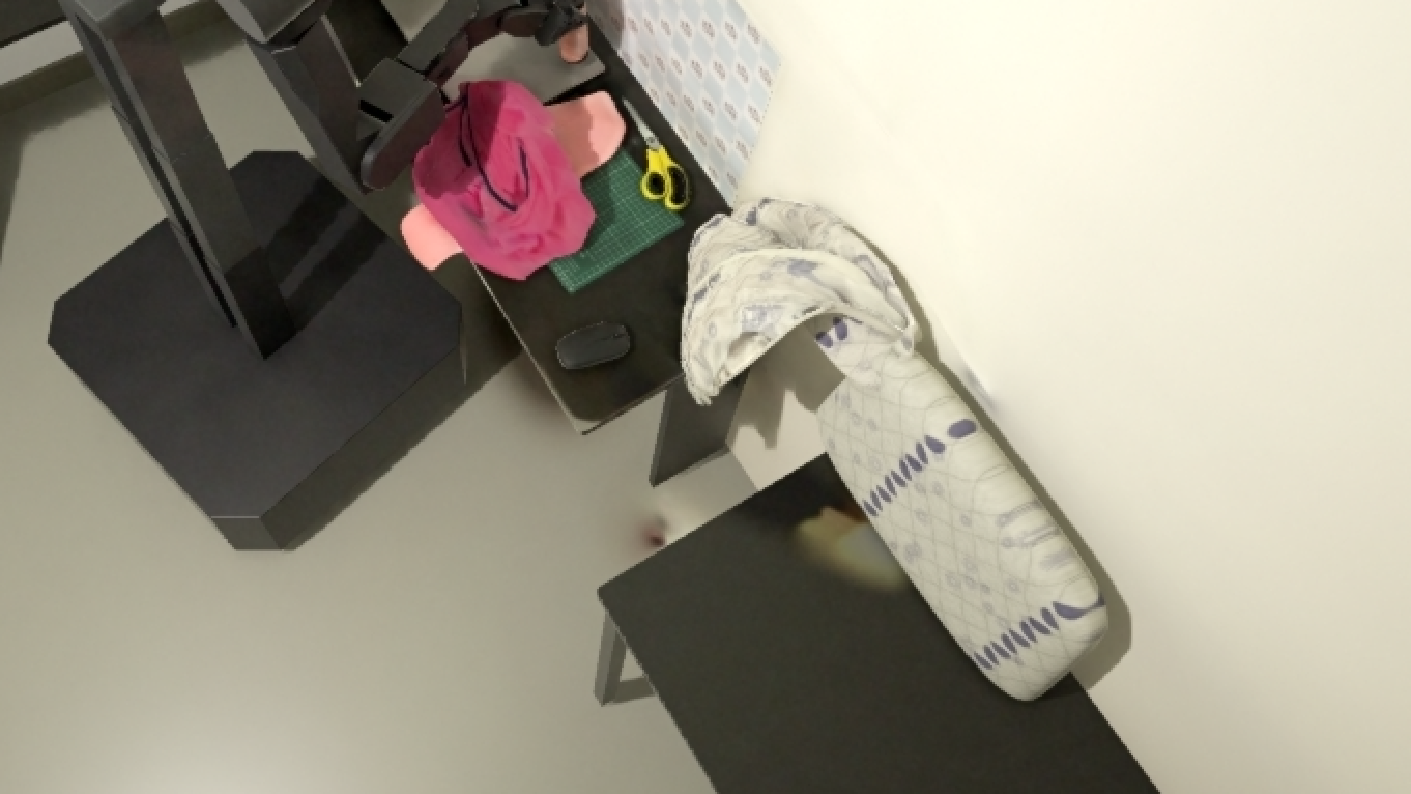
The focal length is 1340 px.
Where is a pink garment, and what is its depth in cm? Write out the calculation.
Location: (500, 200)
Opposite edges: (446, 229), (555, 135)
Apparent size = √((555 - 446)² + (229 - 135)²) = 144 px
True size ≈ 22.0 cm
Distance = focal length · true size / apparent size = 1340 · 22.0 / 144 = 204.7 cm
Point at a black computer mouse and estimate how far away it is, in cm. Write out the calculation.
Location: (581, 345)
Opposite edges: (557, 355), (627, 335)
Apparent size = √((627 - 557)² + (355 - 335)²) = 73 px
True size ≈ 10.9 cm
Distance = focal length · true size / apparent size = 1340 · 10.9 / 73 = 200.1 cm
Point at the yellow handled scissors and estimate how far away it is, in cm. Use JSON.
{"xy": [655, 160], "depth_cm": 214.3}
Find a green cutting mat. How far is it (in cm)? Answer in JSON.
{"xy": [622, 237], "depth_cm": 209.4}
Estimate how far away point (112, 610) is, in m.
2.55
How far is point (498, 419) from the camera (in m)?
2.75
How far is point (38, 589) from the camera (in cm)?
256.2
